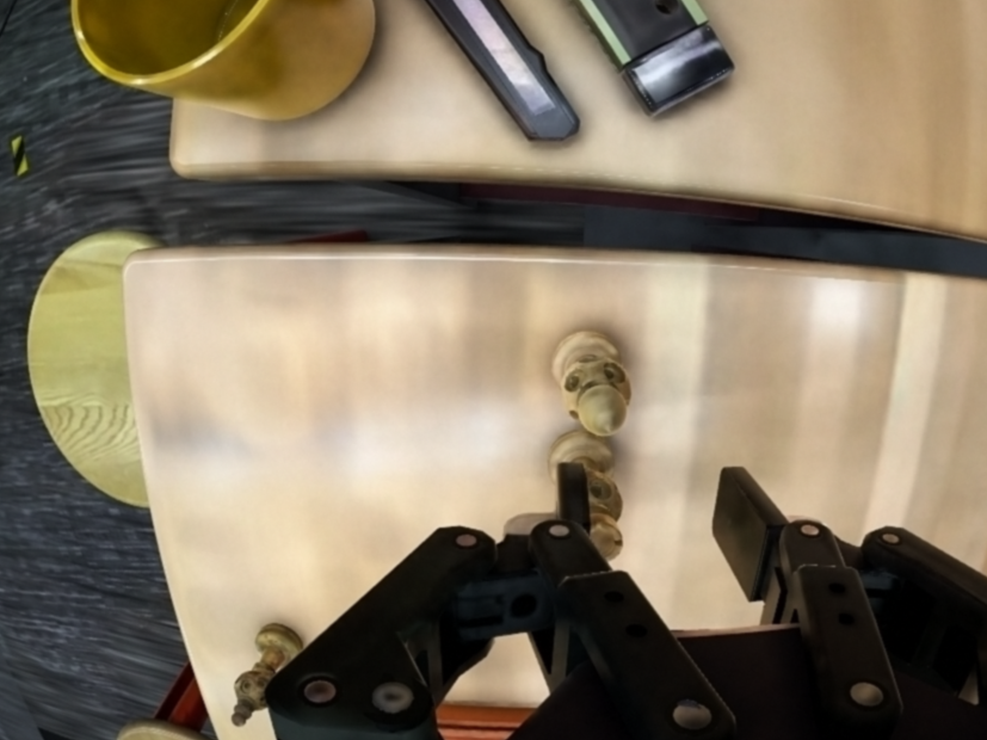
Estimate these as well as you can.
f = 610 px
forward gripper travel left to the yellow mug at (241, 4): 10cm
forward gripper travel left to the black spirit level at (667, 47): 9cm
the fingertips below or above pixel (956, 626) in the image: above
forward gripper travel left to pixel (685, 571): 10cm
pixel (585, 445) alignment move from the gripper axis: 1cm left, 2cm down
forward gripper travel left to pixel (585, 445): 9cm
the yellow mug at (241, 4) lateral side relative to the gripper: left
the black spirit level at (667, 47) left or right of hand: right
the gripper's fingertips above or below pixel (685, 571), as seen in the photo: above
